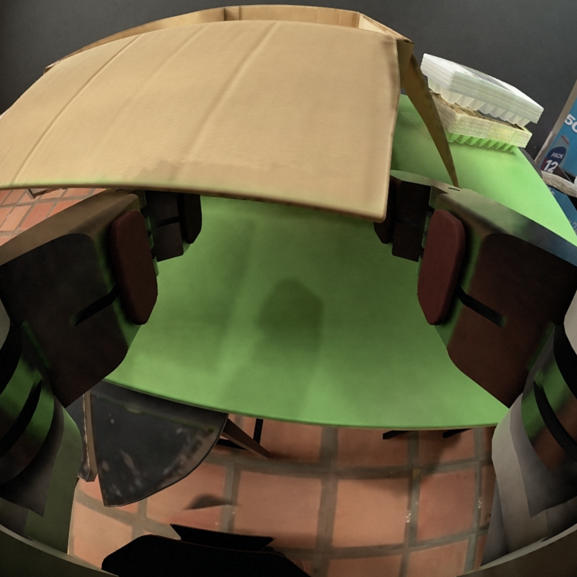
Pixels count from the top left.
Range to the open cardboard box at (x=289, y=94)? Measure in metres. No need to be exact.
around 0.09 metres
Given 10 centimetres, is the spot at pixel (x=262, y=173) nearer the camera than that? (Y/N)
Y
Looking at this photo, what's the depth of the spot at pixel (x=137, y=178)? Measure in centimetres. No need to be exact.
around 8 centimetres
